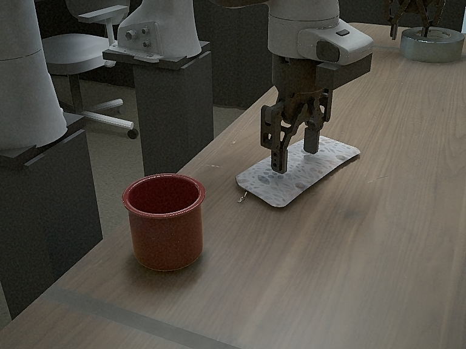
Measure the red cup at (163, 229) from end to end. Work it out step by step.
Physical size ≈ 11.3 cm
Opposite edges: (163, 173), (163, 270)
Size in the image = 270 − 173 = 97 px
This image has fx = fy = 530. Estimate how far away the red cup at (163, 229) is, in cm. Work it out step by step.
Depth = focal length × physical size / size in the image = 530 × 11.3 / 97 = 61.7 cm
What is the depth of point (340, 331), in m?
0.513
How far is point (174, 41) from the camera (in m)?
1.209
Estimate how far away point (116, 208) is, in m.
2.286
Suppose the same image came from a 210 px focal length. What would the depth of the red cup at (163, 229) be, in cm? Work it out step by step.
Depth = focal length × physical size / size in the image = 210 × 11.3 / 97 = 24.5 cm
